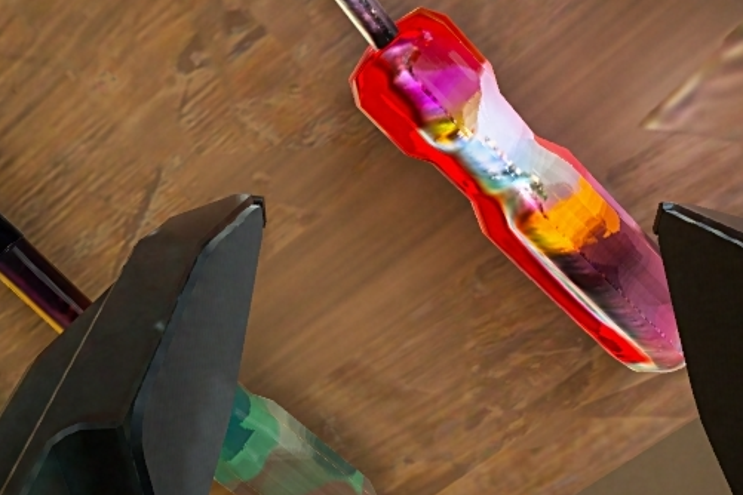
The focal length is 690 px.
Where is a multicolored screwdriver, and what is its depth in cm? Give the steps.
Pixel: (592, 255)
Opposite edges: (362, 111), (452, 22)
Span in pixels = √((452 − 362)² + (111 − 22)²) = 127 px
Physical span ≈ 2.5 cm
Distance from the camera = focal length × physical span / span in pixels = 690 × 2.5 / 127 = 13.6 cm
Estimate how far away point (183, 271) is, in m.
0.074
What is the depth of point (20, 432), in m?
0.064
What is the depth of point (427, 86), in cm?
12.8
